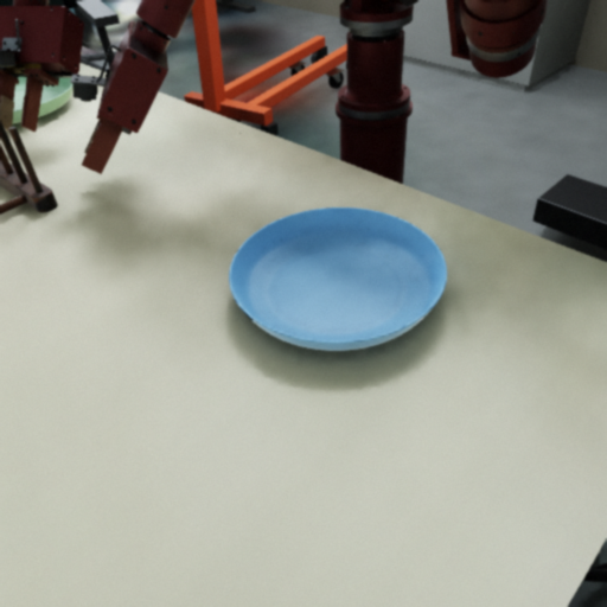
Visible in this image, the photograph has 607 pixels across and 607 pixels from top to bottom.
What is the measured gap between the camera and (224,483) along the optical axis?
0.37m

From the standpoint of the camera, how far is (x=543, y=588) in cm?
30.9

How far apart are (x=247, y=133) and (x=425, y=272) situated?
39.1 centimetres

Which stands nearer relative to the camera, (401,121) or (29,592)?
(29,592)

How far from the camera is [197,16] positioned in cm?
226.5

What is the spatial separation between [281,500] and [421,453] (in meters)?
0.10

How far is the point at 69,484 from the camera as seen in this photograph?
14.79 inches

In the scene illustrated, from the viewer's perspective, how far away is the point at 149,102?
0.56 meters

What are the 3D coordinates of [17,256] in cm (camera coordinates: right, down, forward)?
(-30.2, -4.9, 58.2)

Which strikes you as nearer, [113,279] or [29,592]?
[29,592]

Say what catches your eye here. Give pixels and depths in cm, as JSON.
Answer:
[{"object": "wooden dish rack", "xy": [11, 173], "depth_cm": 68.0}, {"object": "blue plate", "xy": [368, 261], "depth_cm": 53.3}]

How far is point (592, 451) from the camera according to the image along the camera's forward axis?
1.218ft

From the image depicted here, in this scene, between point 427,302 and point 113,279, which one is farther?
point 113,279

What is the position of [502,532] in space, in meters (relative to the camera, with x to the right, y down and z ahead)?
(0.120, 0.139, 0.333)

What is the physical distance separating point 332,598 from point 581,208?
1.69m

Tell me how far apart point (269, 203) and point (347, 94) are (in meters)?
0.49

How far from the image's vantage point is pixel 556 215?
1.74 m

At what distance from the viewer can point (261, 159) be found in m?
0.71
